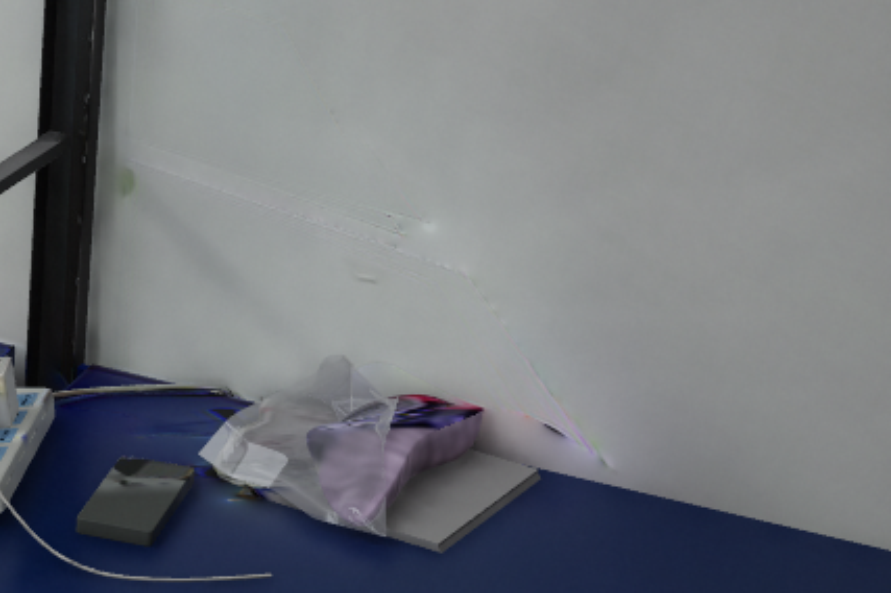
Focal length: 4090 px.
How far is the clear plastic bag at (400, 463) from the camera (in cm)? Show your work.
Real size ≈ 24.7 cm
Endpoints: (250, 407), (506, 504)
Size in pixels = √((506 − 250)² + (504 − 407)²) = 274 px
Depth = focal length × real size ÷ size in pixels = 4090 × 24.7 ÷ 274 = 368.7 cm
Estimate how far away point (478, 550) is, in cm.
360.1
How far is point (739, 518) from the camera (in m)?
3.688
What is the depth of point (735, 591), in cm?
355.2
